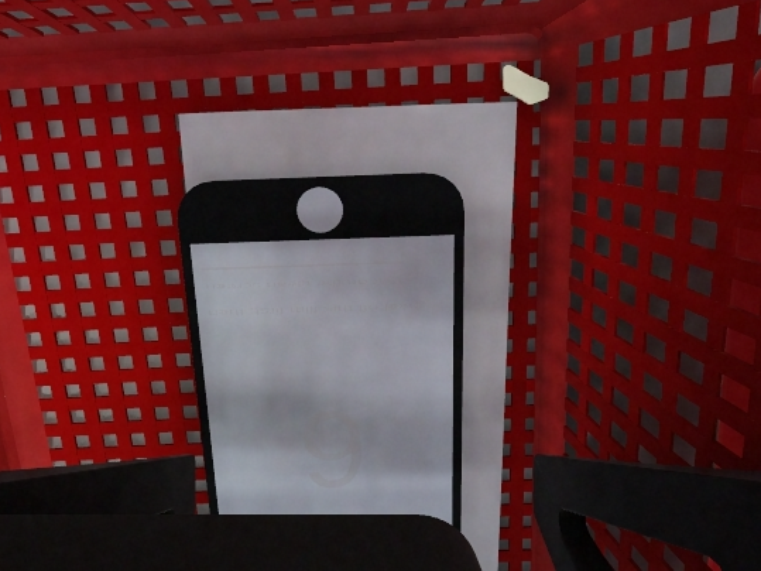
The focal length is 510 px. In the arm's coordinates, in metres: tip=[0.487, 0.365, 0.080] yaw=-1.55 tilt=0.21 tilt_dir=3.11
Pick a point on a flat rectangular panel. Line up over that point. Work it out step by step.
Flat rectangular panel: at (280, 297)
Going straight down, the gripper lands at: (362, 436)
Error right in the image ~ -0.022 m
Error up in the image ~ 0.040 m
Image right, in the arm's axes = (cos(yaw), sin(yaw)) = (cos(-1.55), sin(-1.55)) = (0.021, -1.000)
Image up, in the arm's axes = (-sin(yaw), cos(yaw)) = (1.000, 0.021)
Move = error right * image right + error up * image up = -0.022 * (0.021, -1.000) + 0.040 * (1.000, 0.021) = (0.040, 0.023) m
New position = tip + move = (0.487, 0.365) + (0.040, 0.023) = (0.527, 0.388) m
Distance to move = sqrt(0.040**2 + 0.023**2) = 0.046 m
Lined up already (within 0.02 m)? 0.046 >= 0.02, so no
